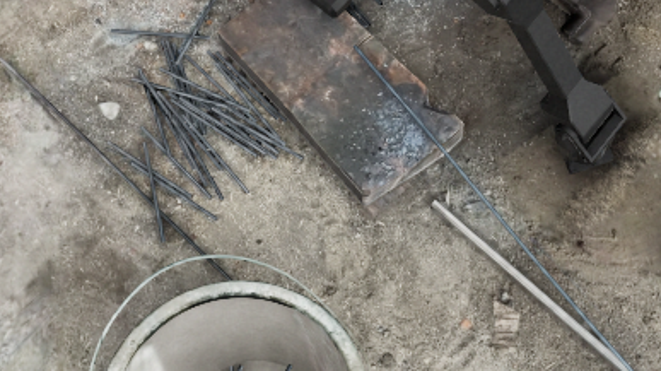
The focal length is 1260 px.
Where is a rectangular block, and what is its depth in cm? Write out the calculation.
Pixel: (272, 38)
Edges: (293, 126), (382, 46)
Span in the image = sqrt((382 - 293)^2 + (126 - 46)^2) = 120 px
Actual span ≈ 17.1 cm
Depth = focal length * actual span / span in the image = 1260 * 17.1 / 120 = 179.6 cm
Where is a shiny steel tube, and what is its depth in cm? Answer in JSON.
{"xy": [549, 301], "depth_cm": 171.1}
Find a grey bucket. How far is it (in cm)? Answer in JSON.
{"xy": [188, 318], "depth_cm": 151.8}
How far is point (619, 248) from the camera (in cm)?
175.5
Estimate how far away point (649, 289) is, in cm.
173.3
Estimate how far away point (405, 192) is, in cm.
178.4
